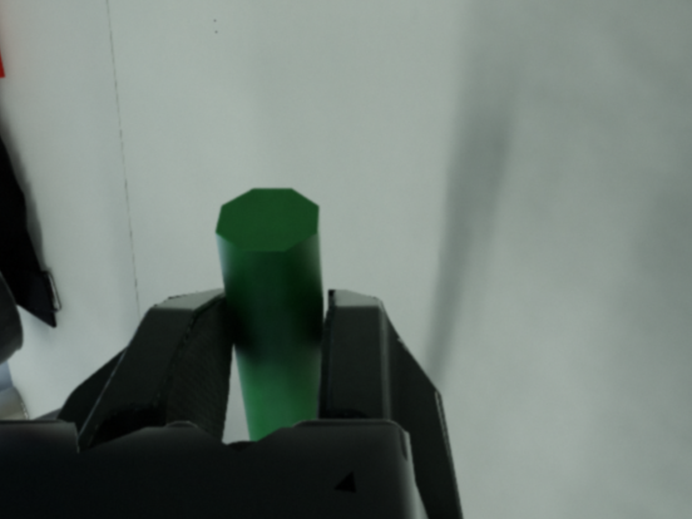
Q: Point (528, 513) or point (660, 58): which one is farther away from the camera?
A: point (528, 513)
Q: What's the distance from my viewpoint to point (527, 261), in cm?
A: approx. 17.0 cm
Q: please estimate depth for point (153, 221)
(Unit: cm)
A: approx. 35.1 cm
